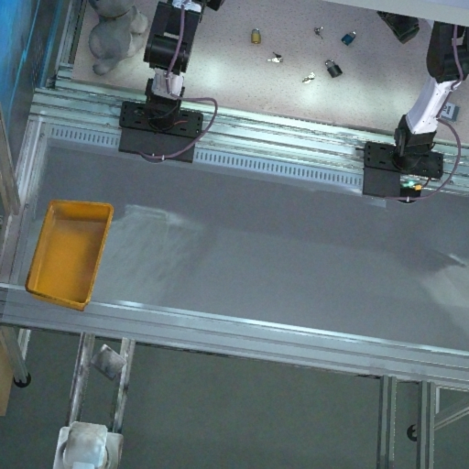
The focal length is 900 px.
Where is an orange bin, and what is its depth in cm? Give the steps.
Position in the image: (59, 250)
Edges: (54, 304), (82, 201)
Apparent size = sqrt((82 - 54)^2 + (304 - 201)^2) = 107 px
Physical size ≈ 23.7 cm
Distance from the camera = focal length * physical size / apparent size = 900 * 23.7 / 107 = 199.3 cm
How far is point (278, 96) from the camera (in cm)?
227.7
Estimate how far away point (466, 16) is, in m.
1.264
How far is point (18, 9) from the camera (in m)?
1.824
